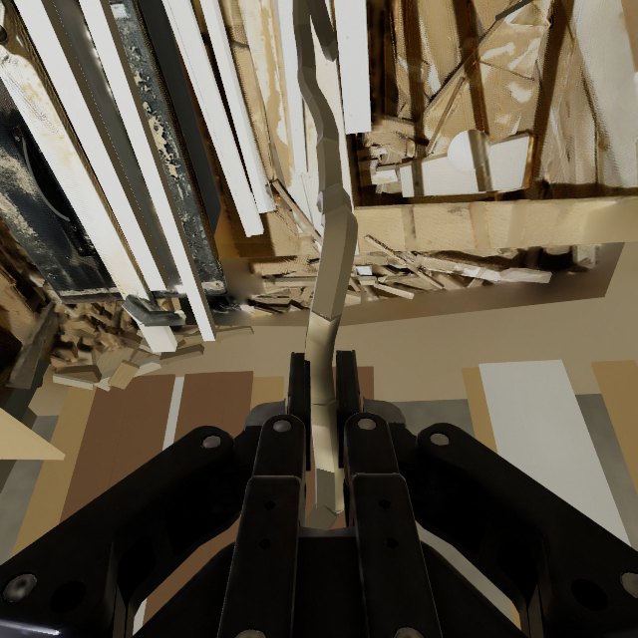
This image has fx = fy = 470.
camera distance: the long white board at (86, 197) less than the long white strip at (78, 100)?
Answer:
no
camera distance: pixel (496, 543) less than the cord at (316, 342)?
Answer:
yes
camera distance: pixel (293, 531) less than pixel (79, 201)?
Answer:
yes
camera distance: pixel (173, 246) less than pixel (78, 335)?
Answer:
yes
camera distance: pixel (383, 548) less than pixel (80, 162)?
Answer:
yes
